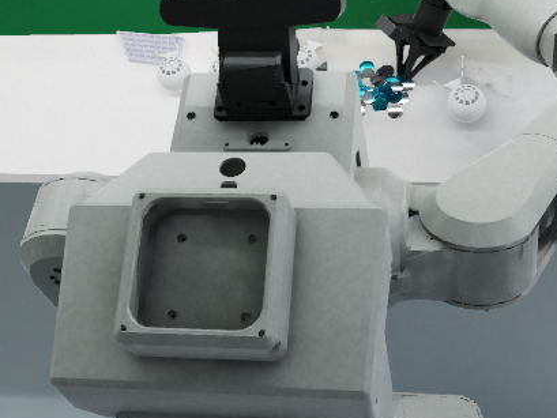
- distance camera the point at (x=221, y=157)
- Judging by eye, the point at (x=221, y=157) is 83.2cm from the camera.
- How far off is the point at (x=384, y=230) from the point at (x=166, y=316)?
- In the real scene, the point at (x=166, y=316) and the point at (x=384, y=230) are separated by 18.9cm, point to point.
- which is deeper the point at (x=123, y=33) or the point at (x=377, y=244)
- Of the point at (x=123, y=33) and the point at (x=377, y=244), the one farther from the camera is the point at (x=123, y=33).
- What's the depth of the point at (x=52, y=217) in this frame?
- The photo places the point at (x=52, y=217) at a depth of 99.2cm.
- What's the depth to the point at (x=384, y=230)?
- The camera's distance to the point at (x=384, y=230) comes out to 76.0cm.
- Camera-to-point at (x=166, y=316) range?
- In this image, the depth of the point at (x=166, y=316) is roughly 75.4cm.
- please estimate depth for the point at (x=181, y=324)
- The distance between the lens and the point at (x=181, y=324) is 75.0cm.
- Determine the distance from the point at (x=52, y=217) to the point at (x=181, y=324).
- Measured point to point, the point at (x=52, y=217) and the point at (x=181, y=324) are 30.3cm apart.
